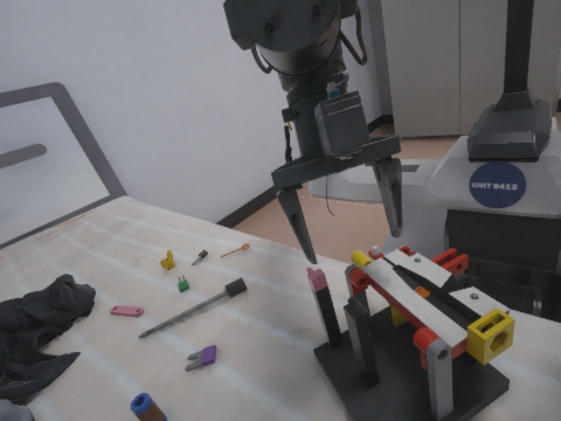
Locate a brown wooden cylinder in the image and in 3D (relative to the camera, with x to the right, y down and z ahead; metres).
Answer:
(145, 405), at (-0.145, 0.210, 0.328)

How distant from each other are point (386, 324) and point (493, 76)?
1.904m

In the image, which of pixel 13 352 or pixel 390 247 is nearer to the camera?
pixel 13 352

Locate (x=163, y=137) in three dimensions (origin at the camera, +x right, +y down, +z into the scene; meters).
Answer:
(-0.539, -0.336, 1.399)

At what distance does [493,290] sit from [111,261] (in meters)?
0.882

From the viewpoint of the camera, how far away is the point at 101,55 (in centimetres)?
119.5

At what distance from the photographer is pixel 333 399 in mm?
318

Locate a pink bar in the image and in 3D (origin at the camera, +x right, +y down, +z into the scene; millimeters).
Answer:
(126, 310), at (-280, 183, 559)

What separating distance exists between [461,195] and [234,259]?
0.450 meters

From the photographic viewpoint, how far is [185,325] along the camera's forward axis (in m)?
0.491

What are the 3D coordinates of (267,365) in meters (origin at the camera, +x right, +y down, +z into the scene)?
(-0.016, 0.198, 0.381)

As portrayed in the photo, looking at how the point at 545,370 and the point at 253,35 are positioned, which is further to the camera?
the point at 545,370

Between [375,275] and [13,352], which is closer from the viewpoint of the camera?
[375,275]

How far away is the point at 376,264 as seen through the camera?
33.6 centimetres

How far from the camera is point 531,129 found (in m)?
0.448

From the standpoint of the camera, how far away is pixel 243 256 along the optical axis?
629 mm

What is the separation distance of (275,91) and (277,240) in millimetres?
951

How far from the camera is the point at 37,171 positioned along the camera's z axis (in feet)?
3.554

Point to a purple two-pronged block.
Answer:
(208,352)

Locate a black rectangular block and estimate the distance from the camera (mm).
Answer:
(239, 285), 512 mm

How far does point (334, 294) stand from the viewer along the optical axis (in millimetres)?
457
